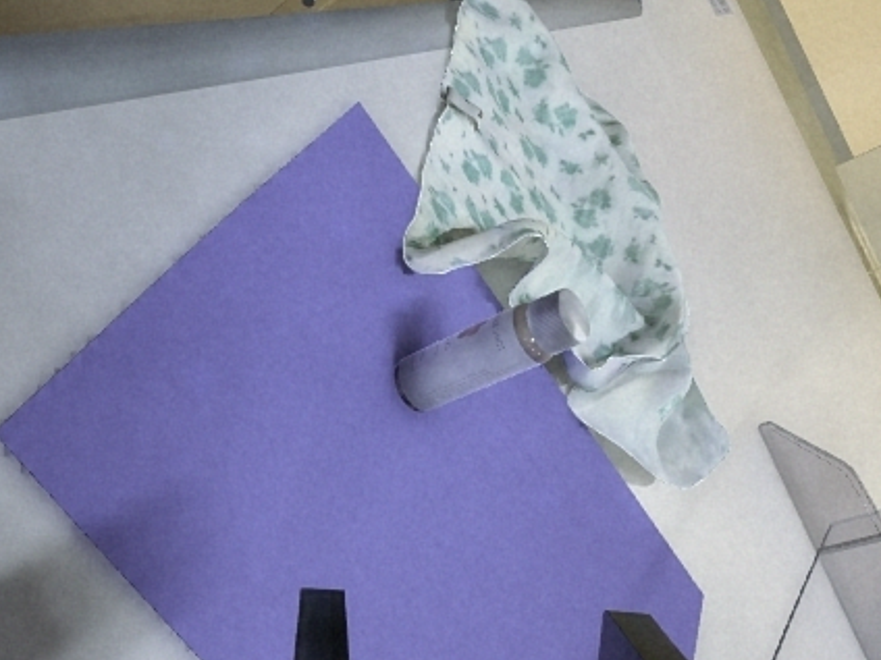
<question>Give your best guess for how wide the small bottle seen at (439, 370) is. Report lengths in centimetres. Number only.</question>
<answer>2.4</answer>
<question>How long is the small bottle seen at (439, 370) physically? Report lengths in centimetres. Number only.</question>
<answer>7.9</answer>
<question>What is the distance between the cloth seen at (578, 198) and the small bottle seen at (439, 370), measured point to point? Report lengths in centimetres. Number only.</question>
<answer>24.6</answer>
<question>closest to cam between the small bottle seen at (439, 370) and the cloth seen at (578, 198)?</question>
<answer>small bottle</answer>
